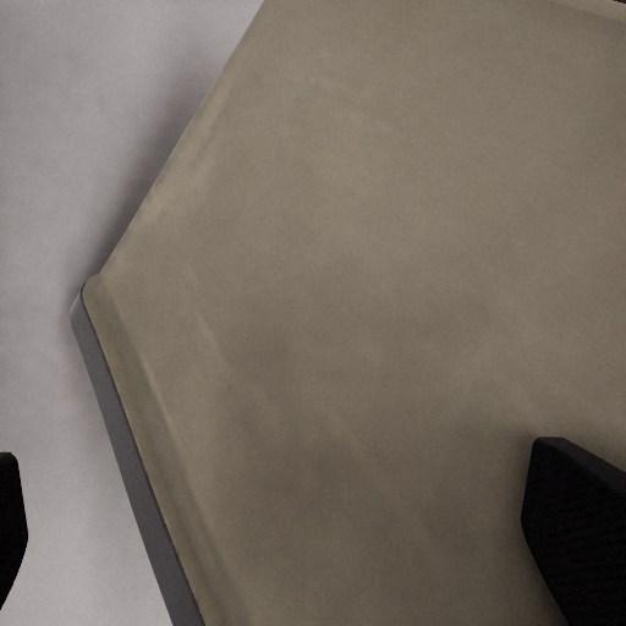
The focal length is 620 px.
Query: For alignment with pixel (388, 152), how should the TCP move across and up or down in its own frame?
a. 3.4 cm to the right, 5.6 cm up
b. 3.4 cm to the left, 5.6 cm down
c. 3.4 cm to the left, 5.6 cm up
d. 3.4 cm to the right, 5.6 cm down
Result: a
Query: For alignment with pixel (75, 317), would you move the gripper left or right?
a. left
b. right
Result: a
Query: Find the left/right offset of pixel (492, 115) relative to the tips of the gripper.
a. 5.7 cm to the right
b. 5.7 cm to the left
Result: a
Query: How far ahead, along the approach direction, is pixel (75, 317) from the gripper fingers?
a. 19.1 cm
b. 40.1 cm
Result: a
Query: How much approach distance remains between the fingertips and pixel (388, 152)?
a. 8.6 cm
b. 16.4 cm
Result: a
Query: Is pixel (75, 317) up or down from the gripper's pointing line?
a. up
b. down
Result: b
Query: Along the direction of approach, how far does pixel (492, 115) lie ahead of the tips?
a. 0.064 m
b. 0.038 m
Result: a
